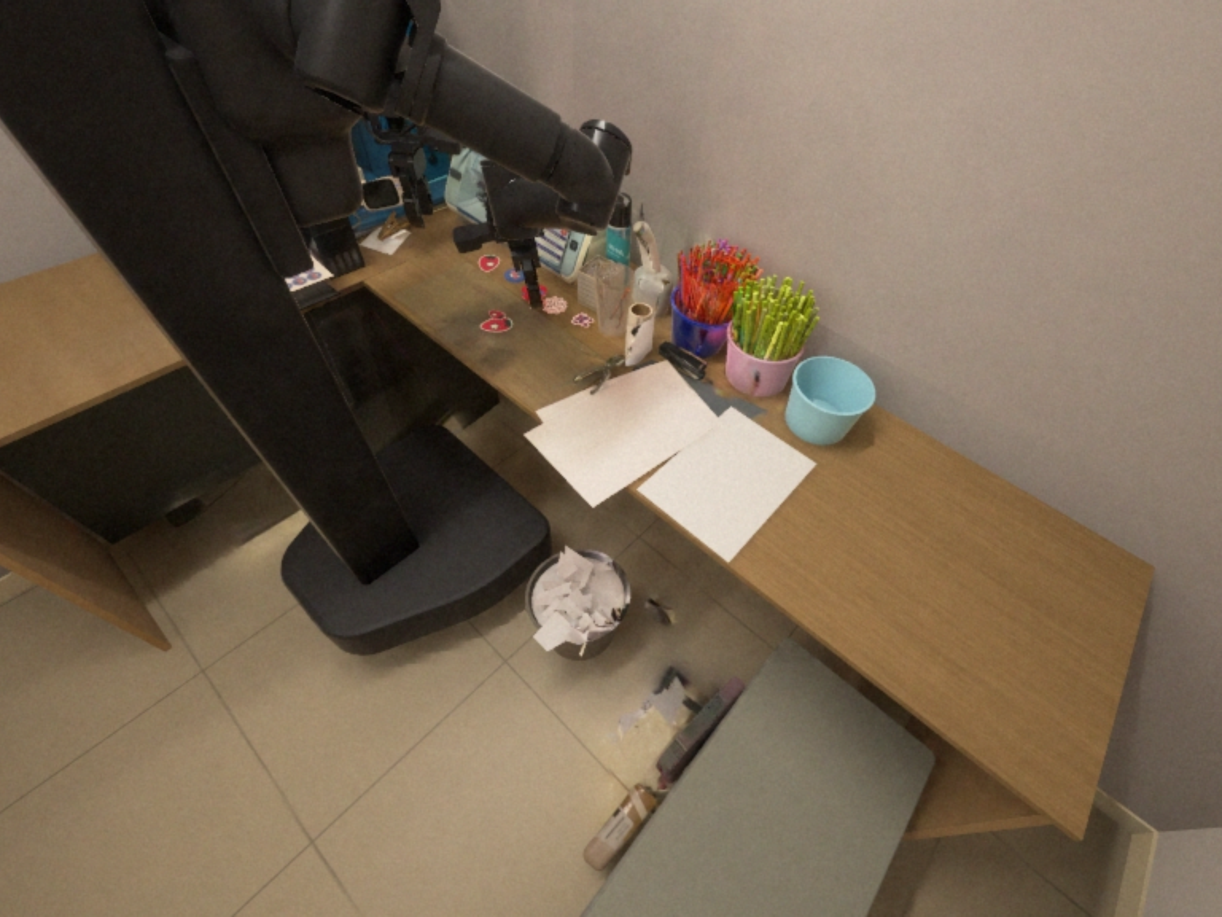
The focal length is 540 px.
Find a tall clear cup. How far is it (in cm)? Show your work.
Pixel: (614, 282)
Edge pixels: (614, 263), (614, 337)
Size in pixels = 337 - 263 = 74 px
Physical size: about 15.8 cm
Depth = focal length * physical size / size in pixels = 540 * 15.8 / 74 = 115.3 cm
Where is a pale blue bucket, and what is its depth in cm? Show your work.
Pixel: (834, 389)
Edge pixels: (822, 445), (839, 358)
Size in pixels = sqrt((839 - 822)^2 + (445 - 358)^2) = 89 px
Physical size: about 18.1 cm
Depth = focal length * physical size / size in pixels = 540 * 18.1 / 89 = 109.8 cm
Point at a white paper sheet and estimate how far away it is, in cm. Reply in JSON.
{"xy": [611, 459], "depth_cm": 101.6}
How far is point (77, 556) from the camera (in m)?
1.375
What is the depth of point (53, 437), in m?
1.371
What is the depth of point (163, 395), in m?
1.511
